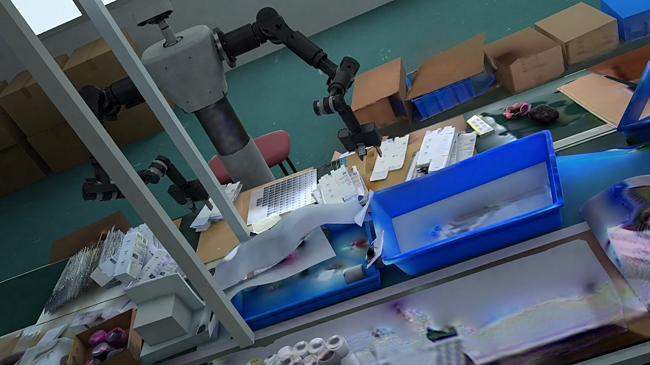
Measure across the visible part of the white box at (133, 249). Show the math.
Real size ≈ 19.9 cm
Edge pixels: (124, 282), (138, 232)
Size in the image = √((138 - 124)² + (282 - 232)²) = 52 px
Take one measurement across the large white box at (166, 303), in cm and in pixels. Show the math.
Real size ≈ 25.9 cm
Edge pixels: (157, 277), (183, 350)
Size in the image = √((183 - 157)² + (350 - 277)²) = 77 px
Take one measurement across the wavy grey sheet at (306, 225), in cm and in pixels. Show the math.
Real size ≈ 58.7 cm
Edge pixels: (214, 273), (363, 196)
Size in the image = √((363 - 214)² + (273 - 196)²) = 168 px
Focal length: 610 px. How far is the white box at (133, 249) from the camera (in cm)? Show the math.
Distance = focal length · real size / size in the image = 610 · 19.9 / 52 = 233.4 cm
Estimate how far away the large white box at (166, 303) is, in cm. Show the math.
Distance = focal length · real size / size in the image = 610 · 25.9 / 77 = 205.2 cm
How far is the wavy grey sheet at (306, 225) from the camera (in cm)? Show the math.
Distance = focal length · real size / size in the image = 610 · 58.7 / 168 = 213.1 cm
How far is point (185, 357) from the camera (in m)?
2.000
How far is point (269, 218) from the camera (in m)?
2.419
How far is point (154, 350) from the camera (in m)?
2.001
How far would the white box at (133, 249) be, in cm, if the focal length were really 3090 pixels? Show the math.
Distance = focal length · real size / size in the image = 3090 · 19.9 / 52 = 1182.5 cm
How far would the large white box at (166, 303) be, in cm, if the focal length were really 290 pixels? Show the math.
Distance = focal length · real size / size in the image = 290 · 25.9 / 77 = 97.5 cm
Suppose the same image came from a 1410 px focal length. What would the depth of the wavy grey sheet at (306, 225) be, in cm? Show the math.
Distance = focal length · real size / size in the image = 1410 · 58.7 / 168 = 492.7 cm
